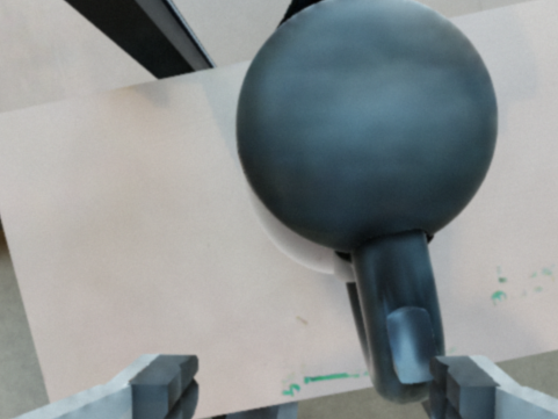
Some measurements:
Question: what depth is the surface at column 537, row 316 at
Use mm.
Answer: 288

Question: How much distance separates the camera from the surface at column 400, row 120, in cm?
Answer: 10

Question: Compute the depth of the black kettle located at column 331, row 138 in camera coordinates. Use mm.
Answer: 104

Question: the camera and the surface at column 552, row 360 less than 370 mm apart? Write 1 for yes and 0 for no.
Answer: 0

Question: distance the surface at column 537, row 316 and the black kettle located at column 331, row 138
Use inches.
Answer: 15

